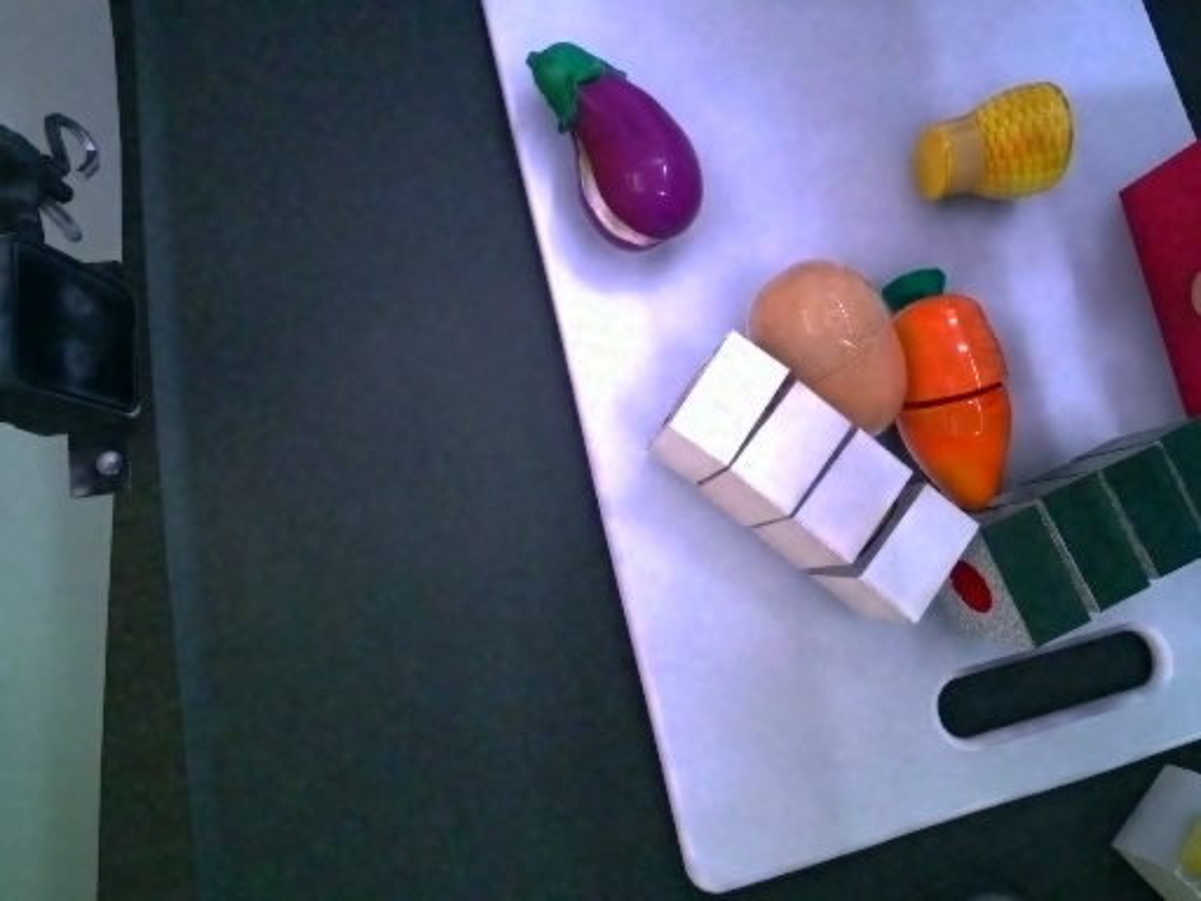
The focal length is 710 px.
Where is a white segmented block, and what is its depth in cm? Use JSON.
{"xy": [709, 418], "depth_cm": 20.5}
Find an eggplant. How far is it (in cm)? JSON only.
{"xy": [653, 144], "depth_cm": 22.1}
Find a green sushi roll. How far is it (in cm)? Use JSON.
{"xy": [1101, 552], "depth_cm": 21.2}
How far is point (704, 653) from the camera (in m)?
0.23
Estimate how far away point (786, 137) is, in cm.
26.8
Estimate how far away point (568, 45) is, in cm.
23.2
